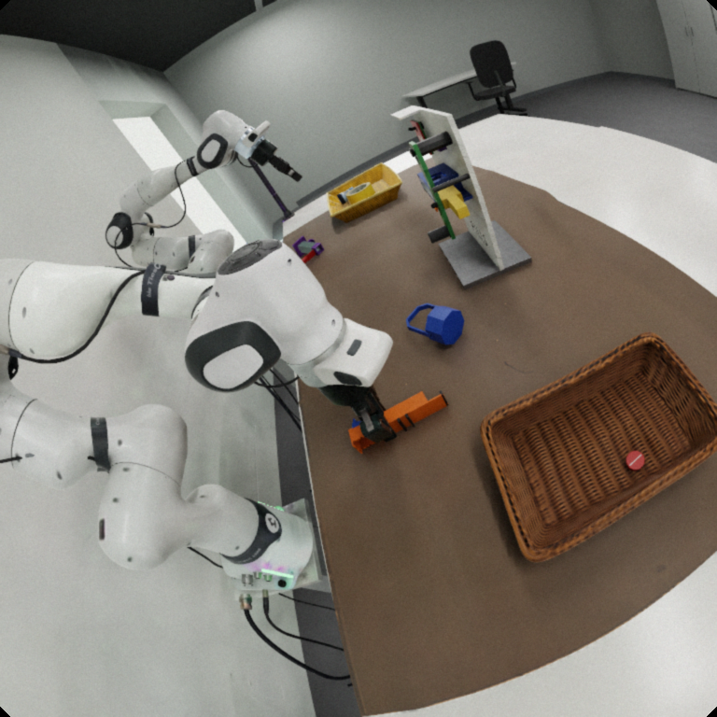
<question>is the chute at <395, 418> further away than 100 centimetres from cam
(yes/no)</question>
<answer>no</answer>
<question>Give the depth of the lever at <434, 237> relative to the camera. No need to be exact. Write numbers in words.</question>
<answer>sixty-two centimetres</answer>
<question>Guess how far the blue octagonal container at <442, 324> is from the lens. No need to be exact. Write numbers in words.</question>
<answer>fifty-seven centimetres</answer>
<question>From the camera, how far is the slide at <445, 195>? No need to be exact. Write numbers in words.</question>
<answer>fifty-seven centimetres</answer>
